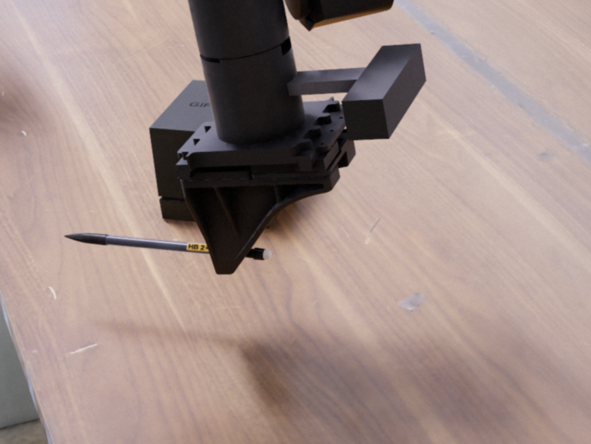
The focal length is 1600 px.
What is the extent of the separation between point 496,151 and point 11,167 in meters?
0.401

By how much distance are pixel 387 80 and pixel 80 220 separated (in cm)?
38.0

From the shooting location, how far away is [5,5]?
1.666m

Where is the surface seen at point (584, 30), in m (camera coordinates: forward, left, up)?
(1.483, -0.267, 0.177)

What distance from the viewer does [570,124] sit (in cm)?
131.8

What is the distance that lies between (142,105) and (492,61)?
31.6 centimetres

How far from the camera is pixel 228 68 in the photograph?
96.3 centimetres

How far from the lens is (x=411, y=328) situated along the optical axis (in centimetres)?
107.3

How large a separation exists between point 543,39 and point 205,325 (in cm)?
53.0

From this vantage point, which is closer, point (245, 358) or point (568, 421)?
point (568, 421)

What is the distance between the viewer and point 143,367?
1060 mm

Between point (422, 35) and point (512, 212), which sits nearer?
point (512, 212)

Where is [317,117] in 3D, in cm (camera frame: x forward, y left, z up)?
(100.2, -1.4, 6.5)

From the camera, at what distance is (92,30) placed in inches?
62.45

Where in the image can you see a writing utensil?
(120, 239)

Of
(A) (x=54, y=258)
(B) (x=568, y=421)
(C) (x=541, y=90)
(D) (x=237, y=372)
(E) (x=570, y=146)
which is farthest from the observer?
(C) (x=541, y=90)

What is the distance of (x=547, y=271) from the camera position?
1.122 m

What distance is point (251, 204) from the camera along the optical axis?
3.350 feet
